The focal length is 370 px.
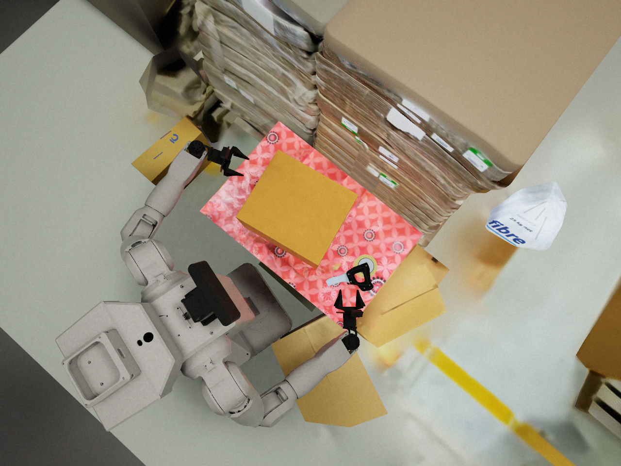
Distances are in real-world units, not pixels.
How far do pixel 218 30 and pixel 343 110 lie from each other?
2.390 feet

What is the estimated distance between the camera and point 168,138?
90.40 inches

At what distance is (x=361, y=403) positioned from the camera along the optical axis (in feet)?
6.016

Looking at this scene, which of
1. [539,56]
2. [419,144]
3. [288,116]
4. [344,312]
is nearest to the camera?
[539,56]

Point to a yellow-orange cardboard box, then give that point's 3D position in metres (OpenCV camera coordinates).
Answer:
(285,209), at (-0.106, -0.102, 1.614)

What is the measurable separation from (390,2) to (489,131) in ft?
1.686

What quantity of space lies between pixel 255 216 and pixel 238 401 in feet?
2.579

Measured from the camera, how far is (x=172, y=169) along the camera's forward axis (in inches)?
59.84

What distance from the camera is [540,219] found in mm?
1985

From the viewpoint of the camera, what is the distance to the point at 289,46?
1.437 m

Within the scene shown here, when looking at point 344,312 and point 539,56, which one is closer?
point 539,56

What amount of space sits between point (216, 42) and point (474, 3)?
1218mm

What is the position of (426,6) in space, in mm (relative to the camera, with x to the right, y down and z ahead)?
(362, -707, 1160)

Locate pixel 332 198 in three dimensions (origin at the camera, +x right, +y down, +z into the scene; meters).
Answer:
(0.096, -0.149, 1.627)

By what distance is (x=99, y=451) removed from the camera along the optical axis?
2336mm

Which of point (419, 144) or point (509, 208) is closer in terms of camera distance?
point (419, 144)

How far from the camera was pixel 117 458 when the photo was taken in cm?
233.0

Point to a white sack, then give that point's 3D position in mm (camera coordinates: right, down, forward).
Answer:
(536, 205), at (1174, -145, 1931)

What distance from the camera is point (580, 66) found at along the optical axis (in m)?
1.110
